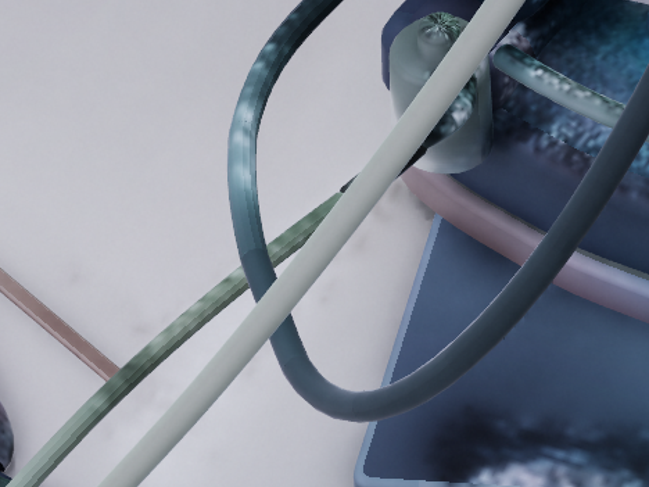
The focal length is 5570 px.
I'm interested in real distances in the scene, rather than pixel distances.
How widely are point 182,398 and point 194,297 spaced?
56.6cm

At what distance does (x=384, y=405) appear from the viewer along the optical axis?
151.8 cm

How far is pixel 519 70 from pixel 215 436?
162mm

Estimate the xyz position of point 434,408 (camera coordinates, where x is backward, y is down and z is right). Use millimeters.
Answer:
(-1821, 54, 36)

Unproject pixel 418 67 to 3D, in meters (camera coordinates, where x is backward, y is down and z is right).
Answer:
(-1.792, -0.057, 0.030)

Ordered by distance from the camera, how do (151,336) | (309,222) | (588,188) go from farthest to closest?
(151,336), (309,222), (588,188)

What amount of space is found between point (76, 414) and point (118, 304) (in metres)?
0.19

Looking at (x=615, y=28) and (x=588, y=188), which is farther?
(x=615, y=28)

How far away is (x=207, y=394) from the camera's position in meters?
1.29

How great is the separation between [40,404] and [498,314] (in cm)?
41.3

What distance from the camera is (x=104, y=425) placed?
6.018 ft

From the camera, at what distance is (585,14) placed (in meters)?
1.84

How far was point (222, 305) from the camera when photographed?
1717 mm

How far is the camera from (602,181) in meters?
1.41

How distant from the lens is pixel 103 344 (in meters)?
1.85

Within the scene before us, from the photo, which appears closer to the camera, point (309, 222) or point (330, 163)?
point (309, 222)

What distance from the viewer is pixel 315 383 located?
1.57 m
